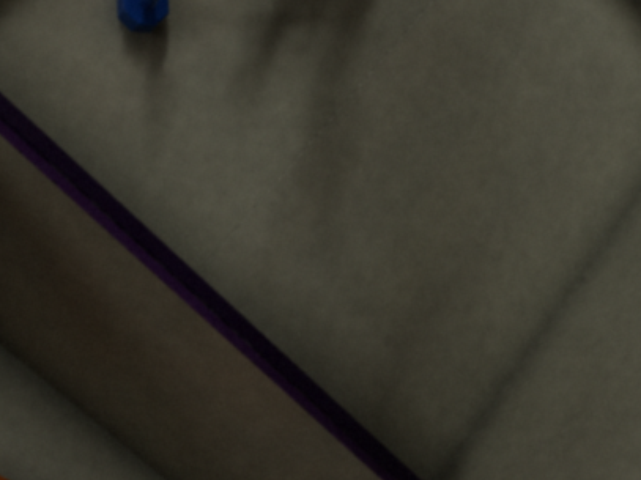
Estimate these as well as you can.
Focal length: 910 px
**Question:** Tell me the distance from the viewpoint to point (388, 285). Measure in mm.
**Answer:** 324 millimeters

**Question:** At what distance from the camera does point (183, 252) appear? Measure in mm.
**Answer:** 294 millimeters

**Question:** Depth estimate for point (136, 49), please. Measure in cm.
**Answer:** 29.0 centimeters

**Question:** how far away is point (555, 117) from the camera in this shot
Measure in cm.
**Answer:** 35.7 centimeters

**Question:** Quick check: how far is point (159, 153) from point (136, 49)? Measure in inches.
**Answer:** 1.3 inches

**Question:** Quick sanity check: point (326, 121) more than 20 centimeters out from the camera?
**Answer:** Yes

